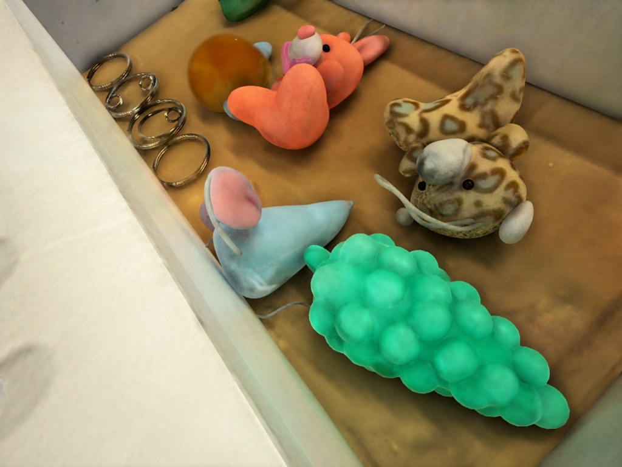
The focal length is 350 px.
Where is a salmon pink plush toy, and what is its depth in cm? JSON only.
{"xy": [305, 111], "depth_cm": 14.4}
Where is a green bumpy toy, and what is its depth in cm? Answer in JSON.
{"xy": [441, 332], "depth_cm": 9.3}
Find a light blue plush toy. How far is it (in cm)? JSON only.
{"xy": [265, 264], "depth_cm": 12.4}
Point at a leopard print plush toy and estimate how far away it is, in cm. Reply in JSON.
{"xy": [469, 124], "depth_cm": 12.4}
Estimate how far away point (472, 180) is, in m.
0.110
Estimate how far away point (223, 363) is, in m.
0.033
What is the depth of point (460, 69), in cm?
16.4
